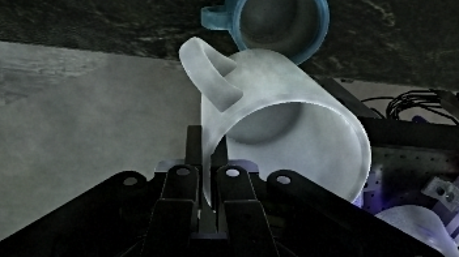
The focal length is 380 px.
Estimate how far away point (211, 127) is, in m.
0.163
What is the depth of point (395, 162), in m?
0.600
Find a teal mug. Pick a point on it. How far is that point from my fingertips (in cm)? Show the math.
Where the fingertips would meet: pixel (206, 146), depth ~ 18.4 cm
Teal mug: pixel (301, 15), depth ~ 37.3 cm
Ahead = object depth - fingertip depth = 37.3 - 18.4 = 18.9 cm
Right of the fingertips ~ 9.6 cm
Down from the fingertips ~ -11.1 cm
Total distance = sqrt(ahead**2 + right**2 + down**2) = sqrt(18.9**2 + 9.6**2 + (-11.1)**2) = 23.9 cm
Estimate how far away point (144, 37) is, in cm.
40.8
